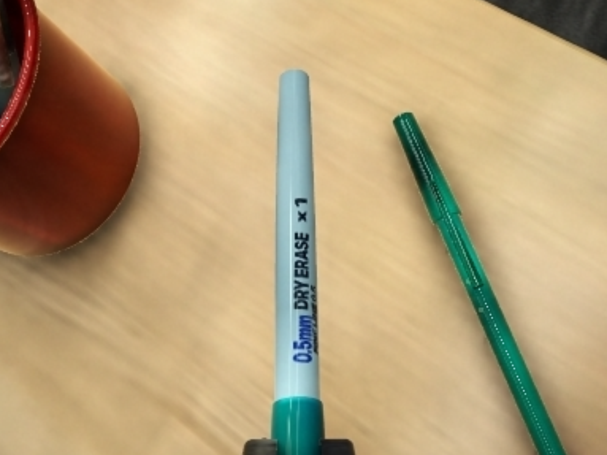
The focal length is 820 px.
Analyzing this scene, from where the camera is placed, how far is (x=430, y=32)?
0.293 meters

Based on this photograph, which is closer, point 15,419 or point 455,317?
point 455,317

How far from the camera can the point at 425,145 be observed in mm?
274

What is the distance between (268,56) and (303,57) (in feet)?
0.045

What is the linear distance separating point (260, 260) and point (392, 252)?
47 millimetres

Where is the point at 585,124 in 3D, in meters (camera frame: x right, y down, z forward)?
(0.092, -0.034, 0.270)

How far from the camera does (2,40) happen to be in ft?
0.774

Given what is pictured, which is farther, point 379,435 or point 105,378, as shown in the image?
point 105,378

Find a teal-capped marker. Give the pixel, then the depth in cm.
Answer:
(292, 268), 19.1 cm

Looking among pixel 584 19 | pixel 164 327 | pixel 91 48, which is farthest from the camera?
pixel 584 19

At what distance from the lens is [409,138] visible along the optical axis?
0.274 metres

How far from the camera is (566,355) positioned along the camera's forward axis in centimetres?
25.3

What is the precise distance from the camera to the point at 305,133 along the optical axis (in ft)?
0.691

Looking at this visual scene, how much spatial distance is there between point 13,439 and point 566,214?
0.684 ft

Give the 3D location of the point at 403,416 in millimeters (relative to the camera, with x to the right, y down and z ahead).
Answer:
(32, 60, 262)

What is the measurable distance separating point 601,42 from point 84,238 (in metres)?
1.186

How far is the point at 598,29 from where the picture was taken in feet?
4.318

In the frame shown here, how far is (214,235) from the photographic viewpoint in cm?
29.5
